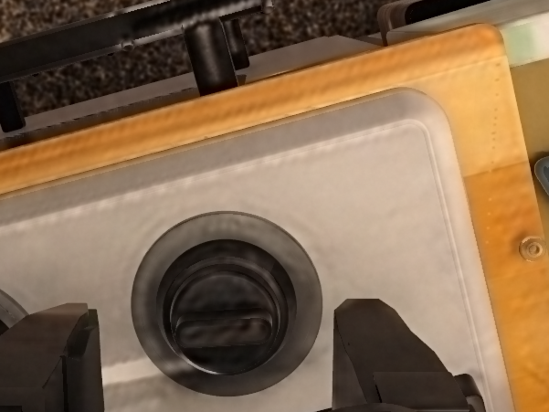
Input: Estimate, in the real 3D scene, the distance from the stove knob near 235,283 to the spot at 297,331. Measure in cm. Number only.
Output: 2.6
Input: Looking at this photo, what's the depth of the stove knob near 235,283 in cm? Number only.
Output: 21.6
Input: From where this photo was taken, how far away is the spot at 315,89 in cm? Number only.
Output: 23.3
Input: Looking at this photo, what's the depth of the spot at 297,331 in cm? Number only.
Output: 23.2
Input: How far from the camera would you say the spot at 406,167 is in cm? Number only.
Output: 22.6
Input: Estimate depth: the spot at 265,319. Measure in cm. Number only.
Output: 21.1
